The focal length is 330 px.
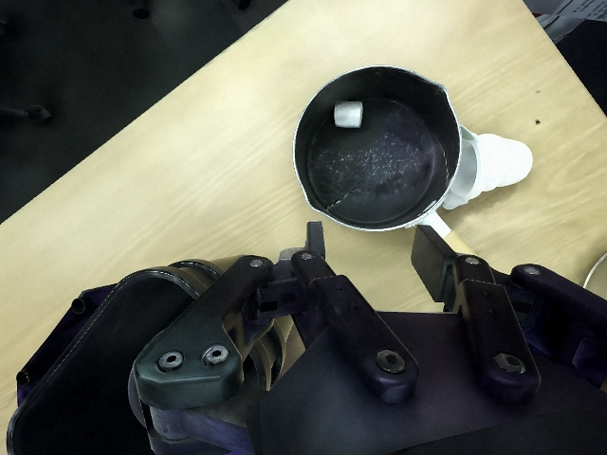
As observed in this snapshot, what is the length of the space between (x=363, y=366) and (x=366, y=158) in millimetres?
351

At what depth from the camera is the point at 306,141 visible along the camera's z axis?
38.9 cm

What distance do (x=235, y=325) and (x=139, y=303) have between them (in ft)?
0.655

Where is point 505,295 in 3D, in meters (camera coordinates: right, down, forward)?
(0.057, 0.019, 0.093)

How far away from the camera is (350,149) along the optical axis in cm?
39.8

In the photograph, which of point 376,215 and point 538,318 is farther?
point 376,215

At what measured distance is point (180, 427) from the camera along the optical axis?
0.074 metres

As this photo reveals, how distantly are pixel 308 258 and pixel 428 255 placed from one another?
0.061 meters

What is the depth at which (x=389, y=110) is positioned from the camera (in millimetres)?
390

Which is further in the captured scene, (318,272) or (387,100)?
(387,100)

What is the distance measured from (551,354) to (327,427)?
0.301ft

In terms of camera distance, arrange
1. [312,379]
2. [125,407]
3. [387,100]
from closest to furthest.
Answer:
[312,379] → [125,407] → [387,100]

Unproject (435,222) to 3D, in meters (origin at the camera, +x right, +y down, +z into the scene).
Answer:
(0.129, -0.005, 0.319)

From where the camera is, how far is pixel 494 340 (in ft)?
0.247

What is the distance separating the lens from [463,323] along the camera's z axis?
0.091 m

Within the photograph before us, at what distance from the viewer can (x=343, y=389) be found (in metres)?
0.070

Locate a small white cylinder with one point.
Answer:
(353,119)

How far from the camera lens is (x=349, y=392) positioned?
0.069 m

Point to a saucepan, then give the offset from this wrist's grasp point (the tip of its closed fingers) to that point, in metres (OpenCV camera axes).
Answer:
(332, 169), offset (0.003, -0.078, 0.233)
